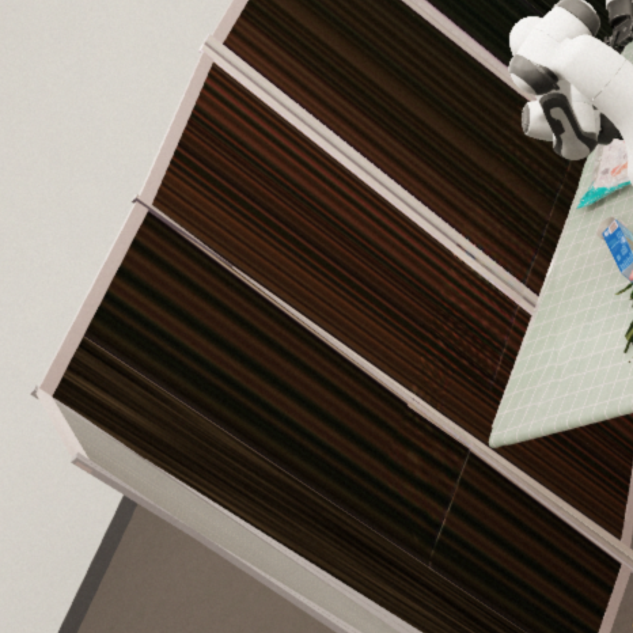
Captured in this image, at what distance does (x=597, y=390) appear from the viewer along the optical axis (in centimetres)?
359.3

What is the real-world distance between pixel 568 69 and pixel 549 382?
0.86 m

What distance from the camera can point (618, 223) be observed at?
3.83 metres

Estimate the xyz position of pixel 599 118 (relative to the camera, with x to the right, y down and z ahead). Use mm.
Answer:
(663, -462, 3747)

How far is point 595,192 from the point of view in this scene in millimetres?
4065

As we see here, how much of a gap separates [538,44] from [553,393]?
87.7 cm

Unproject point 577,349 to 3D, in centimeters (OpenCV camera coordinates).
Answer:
(61.4, 7.8, 375.7)

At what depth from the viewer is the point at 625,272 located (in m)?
3.68

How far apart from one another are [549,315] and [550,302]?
0.05 m

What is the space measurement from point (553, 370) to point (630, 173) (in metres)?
0.70

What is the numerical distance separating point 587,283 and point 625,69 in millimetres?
828

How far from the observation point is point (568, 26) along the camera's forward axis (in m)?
3.25

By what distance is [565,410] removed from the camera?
3646mm

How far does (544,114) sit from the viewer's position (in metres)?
3.69

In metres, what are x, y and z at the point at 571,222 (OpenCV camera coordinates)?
(0.659, -0.244, 4.146)

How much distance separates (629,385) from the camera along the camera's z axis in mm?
3503

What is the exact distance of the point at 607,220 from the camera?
12.854 feet
